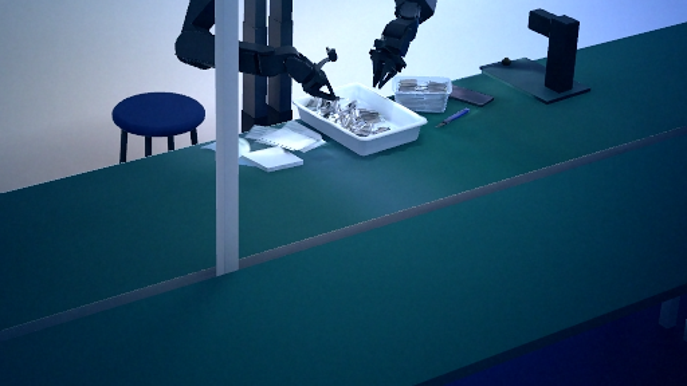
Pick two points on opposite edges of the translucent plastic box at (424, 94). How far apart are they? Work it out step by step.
True size ≈ 16.3 cm
Edges: (394, 94), (449, 94)
Size in pixels = 449 - 394 = 55 px
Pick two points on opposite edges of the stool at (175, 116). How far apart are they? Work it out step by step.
True size ≈ 29.9 cm
Edges: (121, 130), (205, 109)
Size in pixels = √((205 - 121)² + (130 - 109)²) = 87 px
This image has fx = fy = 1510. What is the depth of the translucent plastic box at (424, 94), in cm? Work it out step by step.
Depth = focal length · true size / size in pixels = 1510 · 16.3 / 55 = 447.5 cm
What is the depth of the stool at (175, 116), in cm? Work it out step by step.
Depth = focal length · true size / size in pixels = 1510 · 29.9 / 87 = 519.0 cm
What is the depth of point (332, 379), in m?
3.266
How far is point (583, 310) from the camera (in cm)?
355.4
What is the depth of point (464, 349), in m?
3.391
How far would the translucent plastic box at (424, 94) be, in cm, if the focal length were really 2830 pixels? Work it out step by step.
Depth = focal length · true size / size in pixels = 2830 · 16.3 / 55 = 838.7 cm
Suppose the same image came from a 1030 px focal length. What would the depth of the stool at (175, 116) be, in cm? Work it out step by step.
Depth = focal length · true size / size in pixels = 1030 · 29.9 / 87 = 354.0 cm
